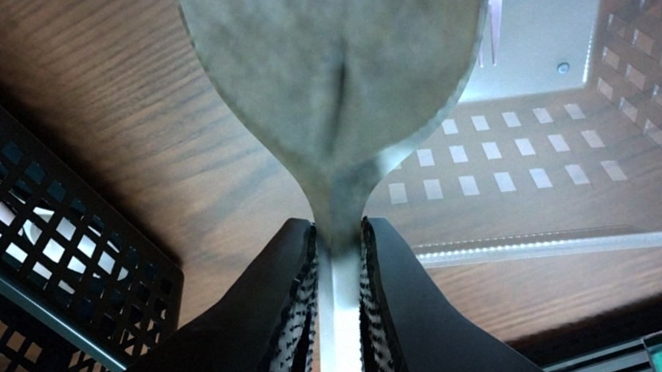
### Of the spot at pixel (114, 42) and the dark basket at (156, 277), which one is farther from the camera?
dark basket at (156, 277)

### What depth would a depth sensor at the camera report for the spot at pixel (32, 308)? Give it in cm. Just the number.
19.5

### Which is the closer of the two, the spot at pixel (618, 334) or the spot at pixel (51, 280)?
spot at pixel (51, 280)

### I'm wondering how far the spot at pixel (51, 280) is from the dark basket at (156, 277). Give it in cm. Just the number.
6.5

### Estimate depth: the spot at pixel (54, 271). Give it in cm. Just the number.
21.6

